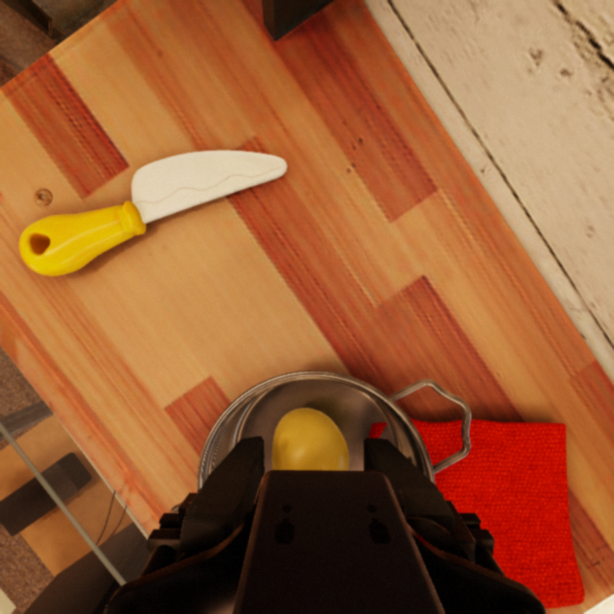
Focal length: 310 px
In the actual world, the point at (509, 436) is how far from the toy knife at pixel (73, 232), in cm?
22.5cm

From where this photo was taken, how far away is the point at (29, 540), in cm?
53.0cm

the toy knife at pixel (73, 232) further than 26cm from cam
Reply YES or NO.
NO

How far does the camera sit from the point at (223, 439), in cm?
13.7cm

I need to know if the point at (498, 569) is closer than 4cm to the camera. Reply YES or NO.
NO

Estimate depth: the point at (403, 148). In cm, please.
15.0cm

